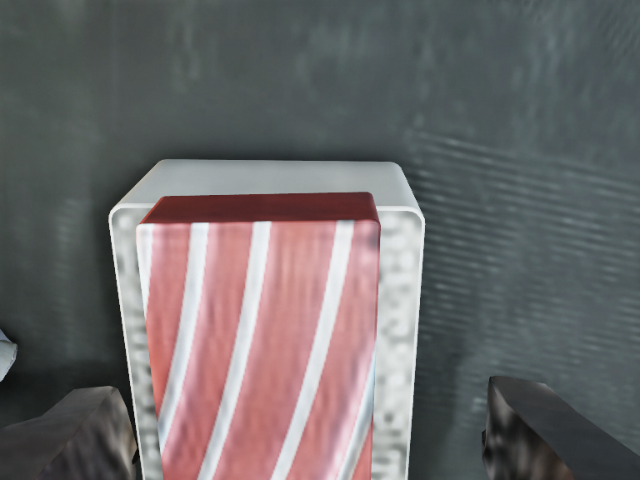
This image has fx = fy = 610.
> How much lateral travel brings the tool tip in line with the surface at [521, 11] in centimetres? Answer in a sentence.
Compared with the fingertips, the surface at [521, 11] sits off to the side by 2.9cm right.
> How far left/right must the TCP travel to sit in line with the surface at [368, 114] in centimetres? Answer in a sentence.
The side-to-side move that centers the gripper on the surface at [368, 114] is 0.9cm right.
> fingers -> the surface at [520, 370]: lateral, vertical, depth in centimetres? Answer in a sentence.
Using the gripper's own axes, the move from the fingertips to the surface at [520, 370] is 3.6cm right, 0.1cm up and 1.1cm forward.
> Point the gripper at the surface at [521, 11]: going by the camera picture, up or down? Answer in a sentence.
From the wrist cam's viewpoint, getting the tool on the surface at [521, 11] means going up.
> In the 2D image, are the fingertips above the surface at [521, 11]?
No.
